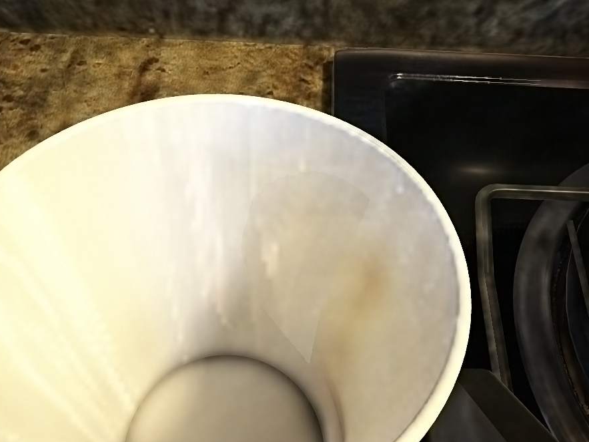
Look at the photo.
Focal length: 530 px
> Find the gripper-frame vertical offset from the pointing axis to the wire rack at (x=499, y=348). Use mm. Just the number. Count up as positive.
-32
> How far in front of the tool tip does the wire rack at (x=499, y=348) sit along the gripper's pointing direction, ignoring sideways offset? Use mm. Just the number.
105
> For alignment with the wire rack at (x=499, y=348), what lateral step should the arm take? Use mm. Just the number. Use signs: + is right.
107
